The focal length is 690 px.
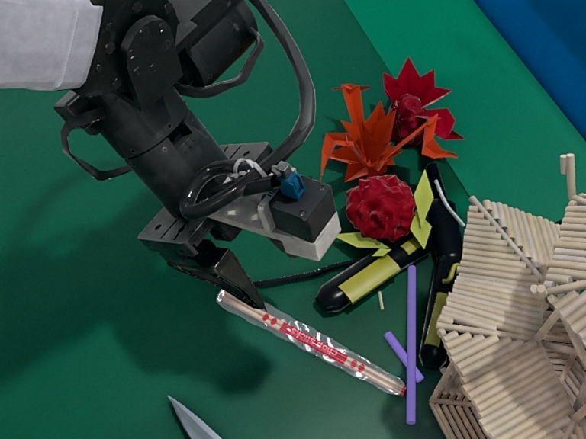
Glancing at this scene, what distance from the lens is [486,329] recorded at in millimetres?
472

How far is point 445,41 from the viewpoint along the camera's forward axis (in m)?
0.783

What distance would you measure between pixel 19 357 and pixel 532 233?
0.423 m

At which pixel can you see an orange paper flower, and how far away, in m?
(371,139), 0.660 m

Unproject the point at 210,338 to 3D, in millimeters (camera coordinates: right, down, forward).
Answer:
(-70, 101, 592)

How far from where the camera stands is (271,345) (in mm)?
590

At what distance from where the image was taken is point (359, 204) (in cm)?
62.8

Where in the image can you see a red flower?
(378, 211)

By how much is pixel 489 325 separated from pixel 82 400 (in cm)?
32.2

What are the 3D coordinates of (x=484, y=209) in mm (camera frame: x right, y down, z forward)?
(144, -7, 524)

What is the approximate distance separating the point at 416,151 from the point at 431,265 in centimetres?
13.7

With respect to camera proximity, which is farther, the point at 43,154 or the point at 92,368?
the point at 43,154

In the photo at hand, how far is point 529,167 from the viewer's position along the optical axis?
68.5 centimetres

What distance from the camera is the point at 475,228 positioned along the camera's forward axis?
0.518 m

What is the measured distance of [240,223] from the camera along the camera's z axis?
1.466ft

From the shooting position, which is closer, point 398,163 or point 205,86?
point 205,86

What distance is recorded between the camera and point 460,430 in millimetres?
555

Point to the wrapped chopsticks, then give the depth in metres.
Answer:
(394, 383), 0.570 metres

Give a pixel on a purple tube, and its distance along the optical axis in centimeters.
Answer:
(412, 379), 56.1 centimeters

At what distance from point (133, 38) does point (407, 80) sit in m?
0.412

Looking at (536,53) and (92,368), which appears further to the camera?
(536,53)
